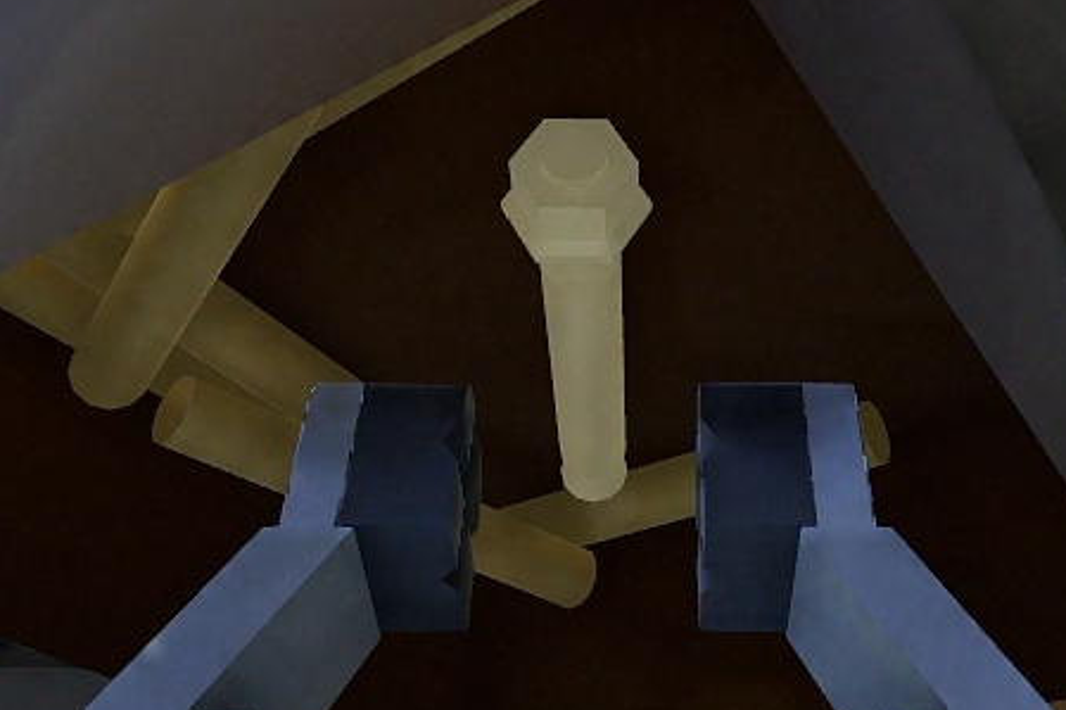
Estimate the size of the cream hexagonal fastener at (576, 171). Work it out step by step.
True span ≈ 1.3 cm
Edges: (576, 118), (576, 263)
Span in the image = 263 − 118 = 145 px
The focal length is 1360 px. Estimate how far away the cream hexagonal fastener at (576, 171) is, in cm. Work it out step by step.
Depth = focal length × true span / span in the image = 1360 × 1.3 / 145 = 12.2 cm
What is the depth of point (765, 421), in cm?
12.3
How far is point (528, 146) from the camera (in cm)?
12.2
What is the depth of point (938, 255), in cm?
8.7
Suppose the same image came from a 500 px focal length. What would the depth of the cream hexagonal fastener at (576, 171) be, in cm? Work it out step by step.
Depth = focal length × true span / span in the image = 500 × 1.3 / 145 = 4.5 cm
